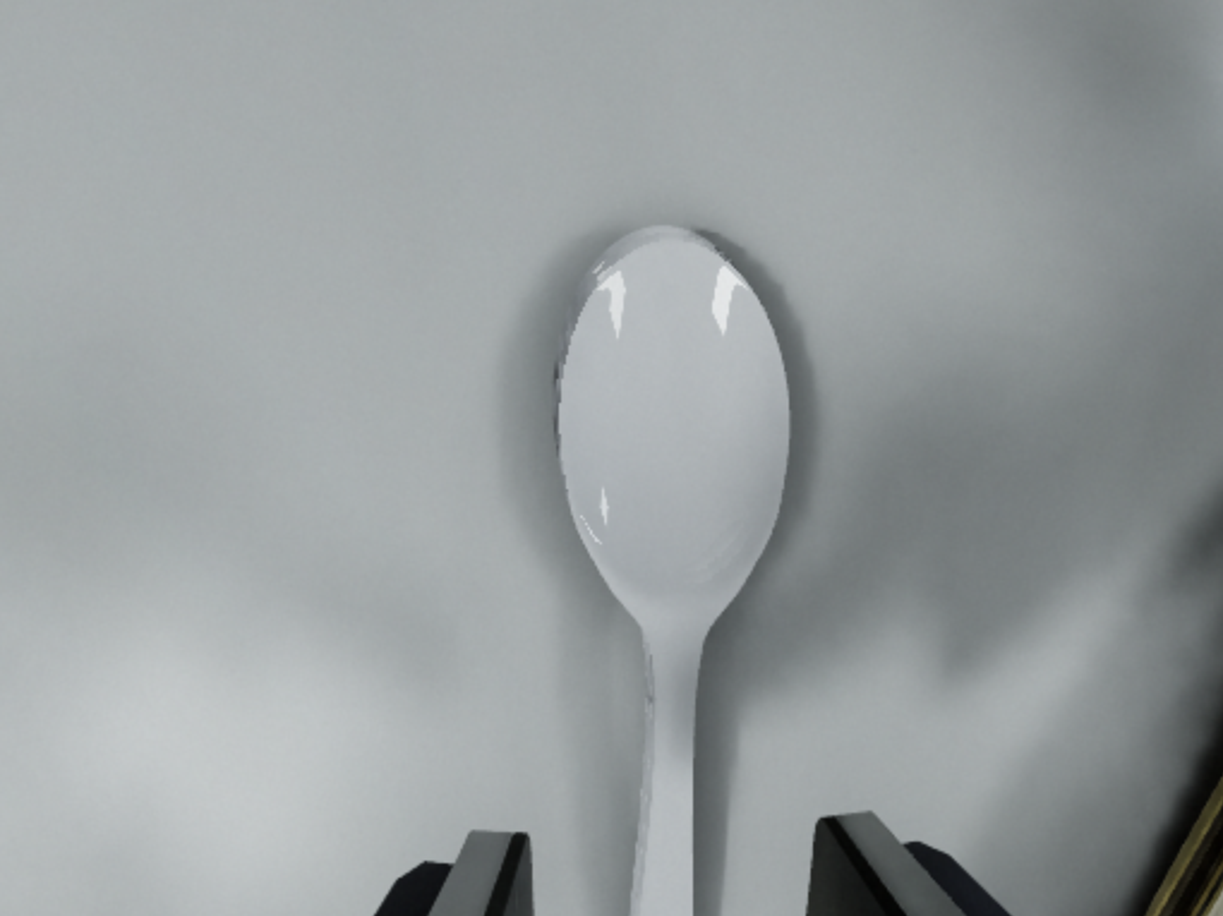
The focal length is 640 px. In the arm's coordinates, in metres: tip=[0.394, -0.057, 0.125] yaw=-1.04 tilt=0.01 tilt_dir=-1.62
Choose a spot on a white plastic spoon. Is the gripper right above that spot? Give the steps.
White plastic spoon: at (636, 380)
Where the gripper would land: (658, 788)
Gap right in the picture ≈ -0.004 m
Gap up in the picture ≈ 0.067 m
Picture right, in the arm's axes = (cos(yaw), sin(yaw)) = (cos(-1.04), sin(-1.04)) = (0.506, -0.862)
Picture up, in the arm's axes = (-sin(yaw), cos(yaw)) = (0.862, 0.506)
Move = gap right × picture right + gap up × picture up = -0.004 × (0.506, -0.862) + 0.067 × (0.862, 0.506) = (0.056, 0.037) m
Target = tip + move = (0.394, -0.057) + (0.056, 0.037) = (0.450, -0.020) m
Length of the move = √(0.056² + 0.037²) = 0.067 m
Lined up (within 0.02 m)? 0.067 ≥ 0.02, so no
